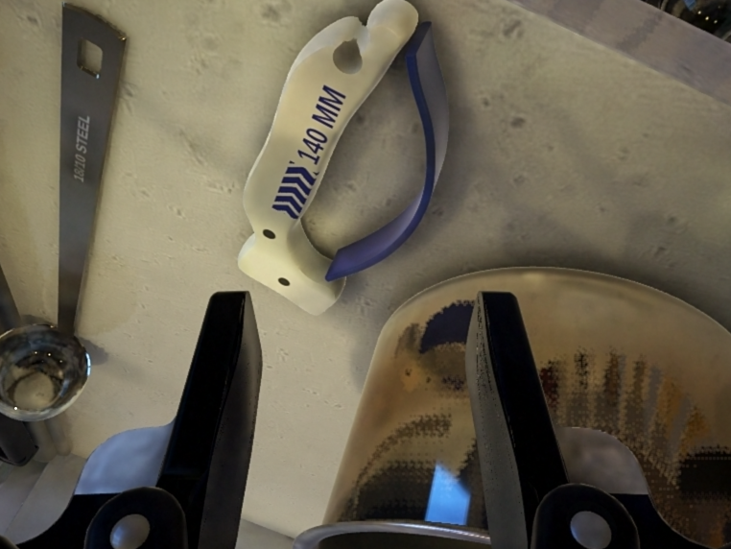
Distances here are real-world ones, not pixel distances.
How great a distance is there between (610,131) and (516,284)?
0.058 metres

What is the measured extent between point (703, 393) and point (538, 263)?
0.223 ft

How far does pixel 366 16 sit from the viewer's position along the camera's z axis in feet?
0.518

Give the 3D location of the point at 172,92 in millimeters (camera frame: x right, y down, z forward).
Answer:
(-67, -63, 198)

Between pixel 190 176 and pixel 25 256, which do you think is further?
pixel 25 256

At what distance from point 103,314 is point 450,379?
0.804 feet

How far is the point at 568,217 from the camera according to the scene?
0.630 ft

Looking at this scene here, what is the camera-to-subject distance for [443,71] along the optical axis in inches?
6.46

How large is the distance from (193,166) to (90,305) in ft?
0.533

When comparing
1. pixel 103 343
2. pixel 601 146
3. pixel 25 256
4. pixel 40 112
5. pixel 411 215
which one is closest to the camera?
pixel 601 146

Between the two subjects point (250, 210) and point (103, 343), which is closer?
point (250, 210)

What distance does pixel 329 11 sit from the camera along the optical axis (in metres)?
0.160

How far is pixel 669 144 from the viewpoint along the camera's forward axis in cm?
16.2

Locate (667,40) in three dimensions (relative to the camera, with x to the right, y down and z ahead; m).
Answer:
(0.084, -0.065, 0.159)

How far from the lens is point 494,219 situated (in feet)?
0.661

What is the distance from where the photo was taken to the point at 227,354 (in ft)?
0.296

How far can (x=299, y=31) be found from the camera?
0.167 metres

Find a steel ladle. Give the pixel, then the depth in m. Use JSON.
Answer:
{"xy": [24, 365], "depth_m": 0.376}
